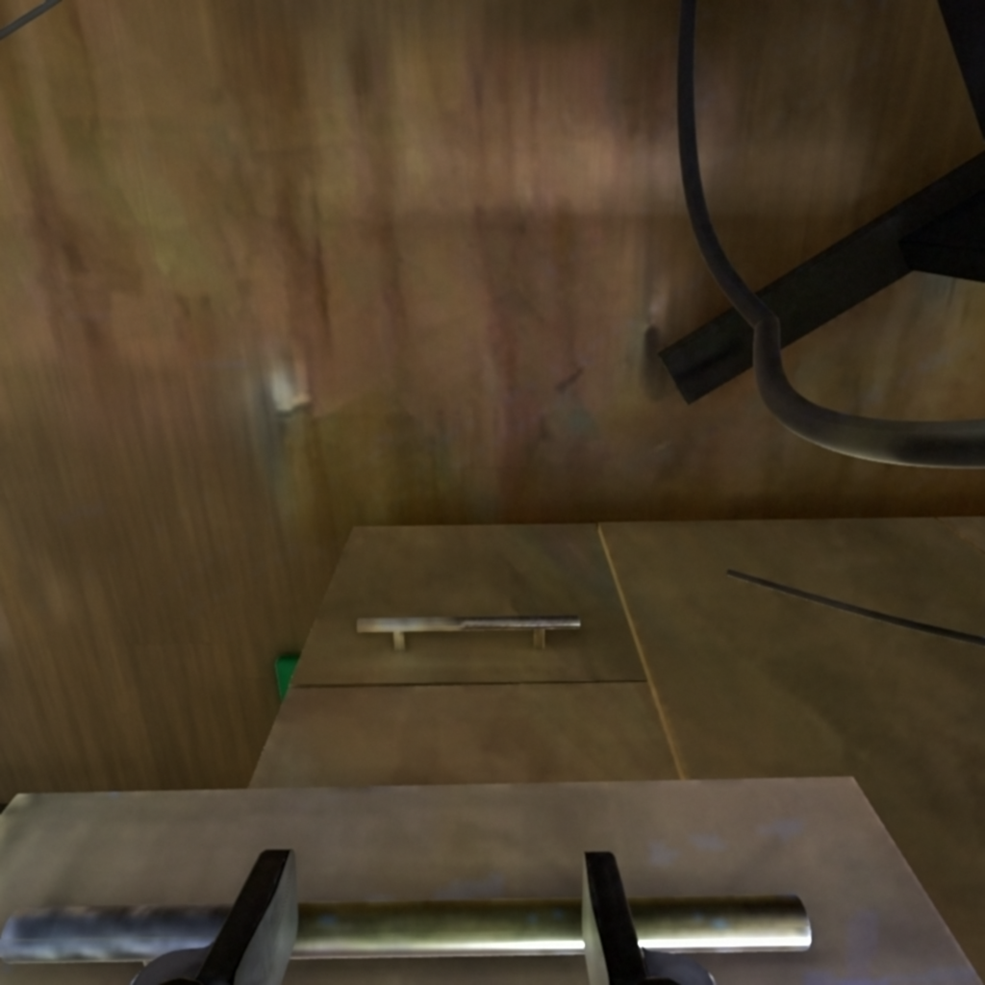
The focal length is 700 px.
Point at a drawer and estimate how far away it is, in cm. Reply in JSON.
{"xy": [492, 608], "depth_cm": 68.9}
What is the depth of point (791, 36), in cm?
73.7
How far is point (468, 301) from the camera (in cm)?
84.1
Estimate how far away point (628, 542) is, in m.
0.81
